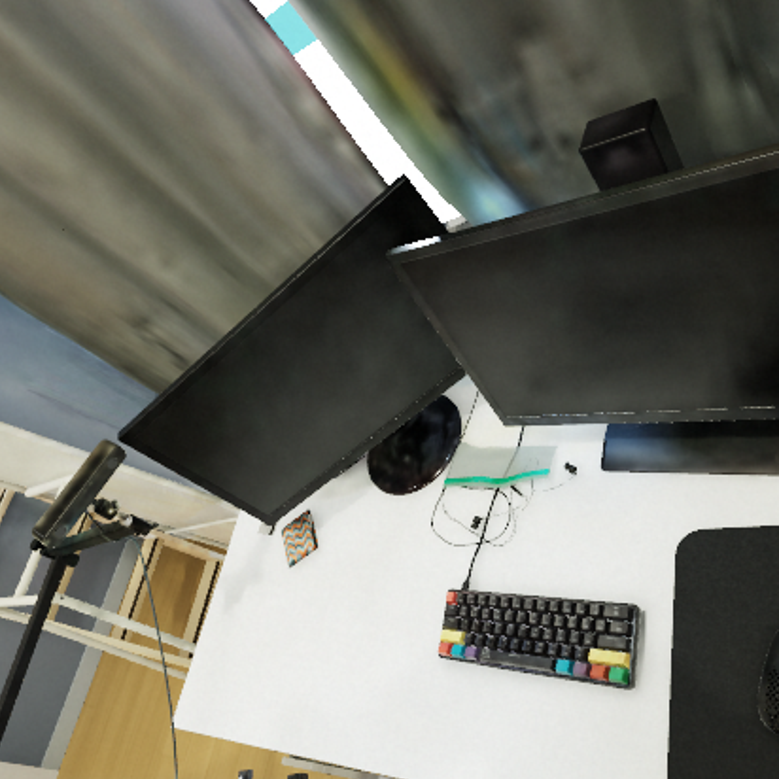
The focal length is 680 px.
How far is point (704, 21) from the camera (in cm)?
64.1
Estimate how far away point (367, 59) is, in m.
0.73
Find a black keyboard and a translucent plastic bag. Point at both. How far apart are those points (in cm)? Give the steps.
Black keyboard: pixel (539, 645), depth ≈ 91.3 cm
Translucent plastic bag: pixel (466, 460), depth ≈ 117.0 cm
Offset across the image ≈ 26.6 cm
Depth offset = 117.0 - 91.3 = 25.7 cm
Straight-line distance = √(offset across the image² + depth offset²) = √(26.6² + 25.7²) = 37.0 cm
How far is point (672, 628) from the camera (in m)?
0.85
